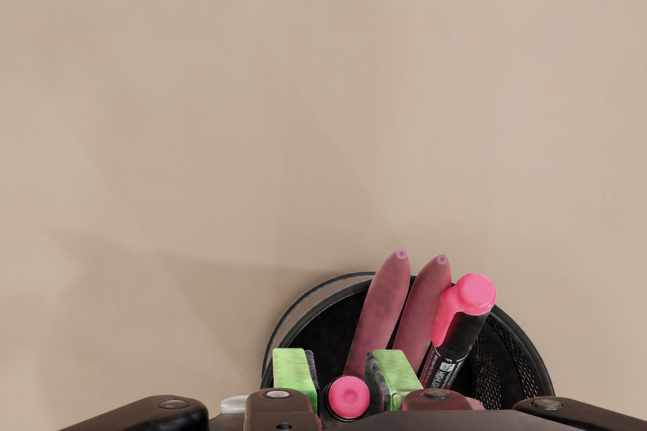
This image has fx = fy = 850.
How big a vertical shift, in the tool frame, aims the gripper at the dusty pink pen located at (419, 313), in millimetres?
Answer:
I'd say 16 millimetres up.
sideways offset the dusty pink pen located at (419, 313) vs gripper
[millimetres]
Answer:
Estimate: 22 millimetres to the right.
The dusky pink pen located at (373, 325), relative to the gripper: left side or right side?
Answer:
It's right for the dusky pink pen located at (373, 325).
